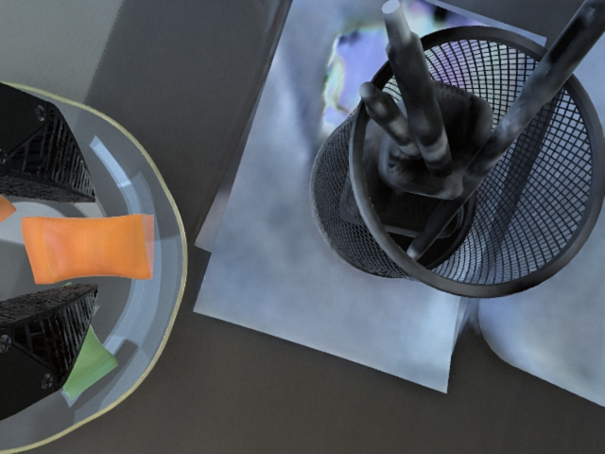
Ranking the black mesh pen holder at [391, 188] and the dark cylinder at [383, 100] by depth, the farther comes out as the black mesh pen holder.
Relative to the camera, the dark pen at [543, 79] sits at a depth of 6 inches.
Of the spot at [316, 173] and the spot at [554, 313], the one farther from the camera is the spot at [316, 173].
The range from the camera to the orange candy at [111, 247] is 8 inches.
